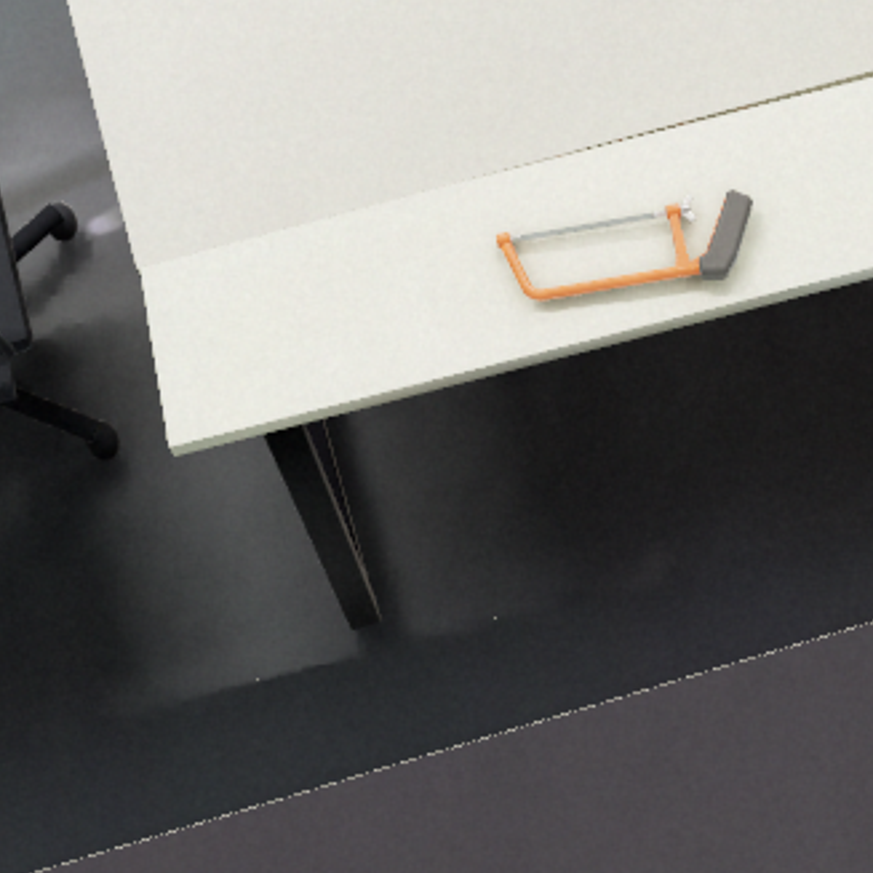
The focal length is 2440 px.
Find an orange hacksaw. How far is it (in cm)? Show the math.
Location: (716, 265)
Endpoints: (507, 262), (744, 232)
Size in the image = √((744 − 507)² + (262 − 232)²) = 239 px
Physical size ≈ 23.0 cm
Distance from the camera = focal length × physical size ÷ size in the image = 2440 × 23.0 ÷ 239 = 234.8 cm
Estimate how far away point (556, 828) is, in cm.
292.2
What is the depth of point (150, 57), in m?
2.473
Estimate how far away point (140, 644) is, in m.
3.030
